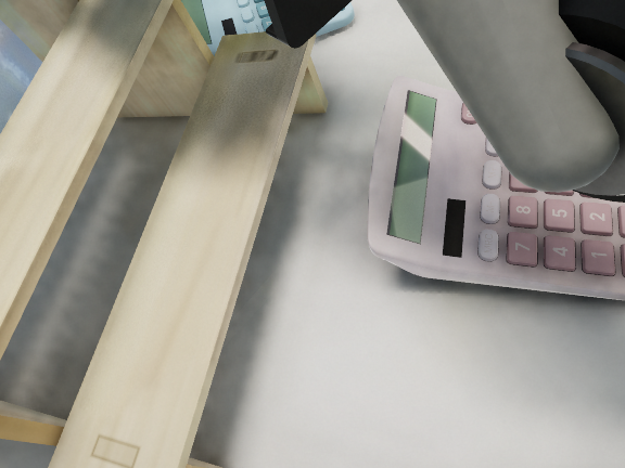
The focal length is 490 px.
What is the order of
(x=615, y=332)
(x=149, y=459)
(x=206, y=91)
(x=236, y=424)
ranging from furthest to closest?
(x=206, y=91)
(x=236, y=424)
(x=615, y=332)
(x=149, y=459)

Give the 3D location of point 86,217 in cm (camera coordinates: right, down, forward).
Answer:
(-18.2, -1.3, 38.8)

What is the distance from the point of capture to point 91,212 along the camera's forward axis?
38.8 centimetres

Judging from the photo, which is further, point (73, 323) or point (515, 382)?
point (73, 323)

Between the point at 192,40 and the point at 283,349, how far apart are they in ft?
0.69

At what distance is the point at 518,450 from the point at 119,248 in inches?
11.25

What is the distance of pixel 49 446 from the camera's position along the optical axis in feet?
1.00

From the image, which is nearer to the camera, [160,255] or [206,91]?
[160,255]

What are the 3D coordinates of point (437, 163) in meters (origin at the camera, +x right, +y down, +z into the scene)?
(0.071, -0.041, 0.286)

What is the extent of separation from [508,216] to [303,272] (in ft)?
0.40

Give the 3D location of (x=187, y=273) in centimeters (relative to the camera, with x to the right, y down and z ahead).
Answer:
(-6.9, 2.2, 26.7)

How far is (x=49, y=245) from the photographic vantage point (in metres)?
0.23

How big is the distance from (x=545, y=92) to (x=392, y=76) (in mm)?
278

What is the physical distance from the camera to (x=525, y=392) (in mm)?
246

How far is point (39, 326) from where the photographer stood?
0.35m

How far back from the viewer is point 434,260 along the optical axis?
26.1cm

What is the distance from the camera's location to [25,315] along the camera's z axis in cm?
35.9

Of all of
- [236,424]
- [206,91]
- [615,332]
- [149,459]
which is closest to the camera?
[149,459]

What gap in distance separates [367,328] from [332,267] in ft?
0.15

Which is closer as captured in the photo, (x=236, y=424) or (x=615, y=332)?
(x=615, y=332)

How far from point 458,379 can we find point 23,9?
367 mm

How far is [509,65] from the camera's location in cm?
10.1

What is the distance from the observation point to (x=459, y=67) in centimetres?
10.9
